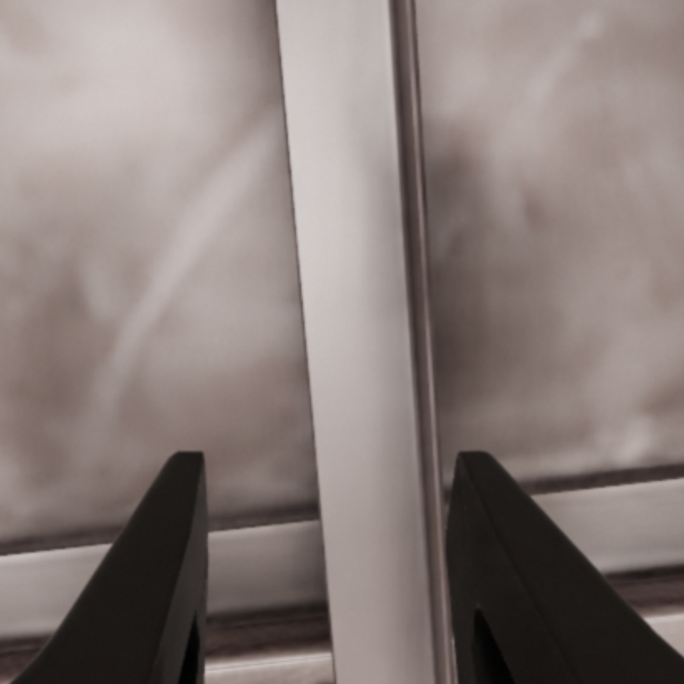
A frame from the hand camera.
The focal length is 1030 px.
- What's the extra depth of the surface at (608, 363) beyond the surface at (618, 629), in metres? No need to be exact. Return JSON.
- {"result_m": 0.13}
- Distance of the long silver metal strip at pixel (370, 107) from the lens, in metres? No need to be exact. Return JSON.
- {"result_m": 0.16}
- Depth reading at the surface at (661, 433), in metres? No need to be exact. Return JSON.
- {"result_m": 0.21}
